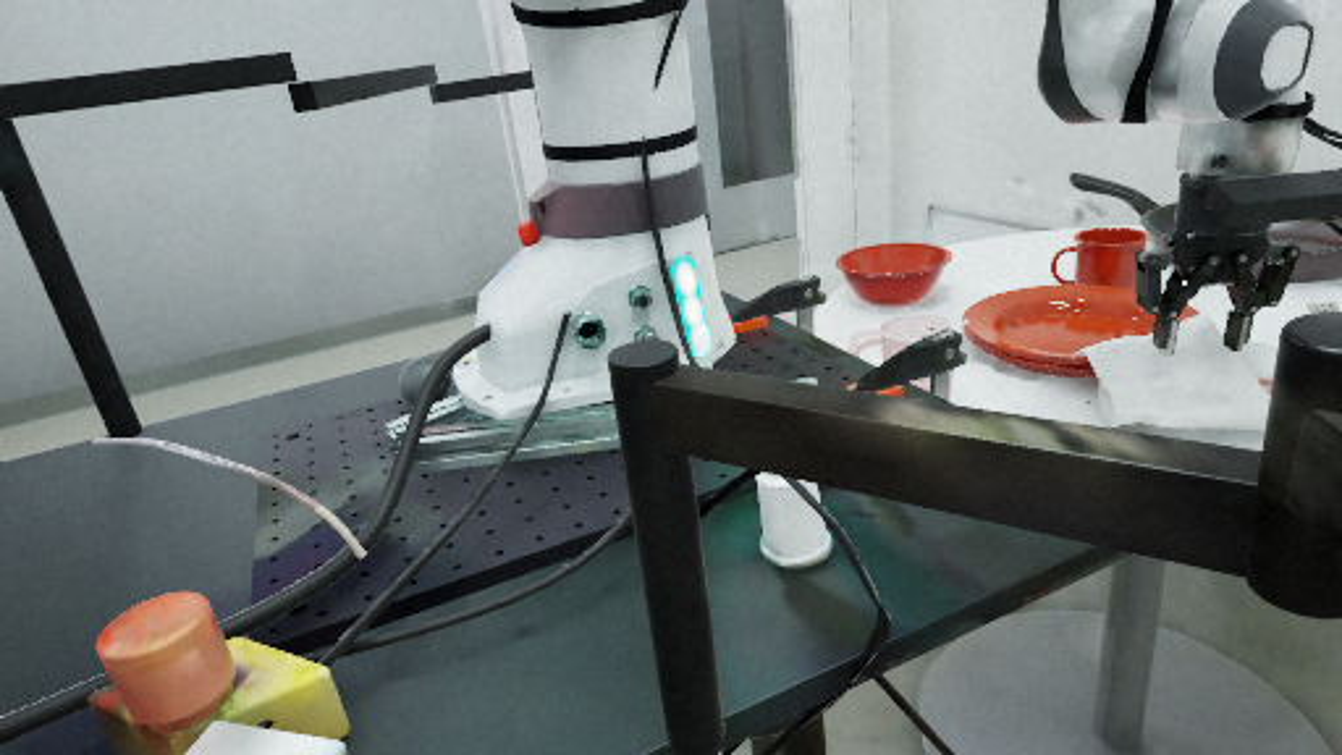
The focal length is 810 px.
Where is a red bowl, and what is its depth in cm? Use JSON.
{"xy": [884, 284], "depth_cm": 113.0}
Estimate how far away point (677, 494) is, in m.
0.298
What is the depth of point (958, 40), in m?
2.082
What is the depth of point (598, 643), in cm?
42.0
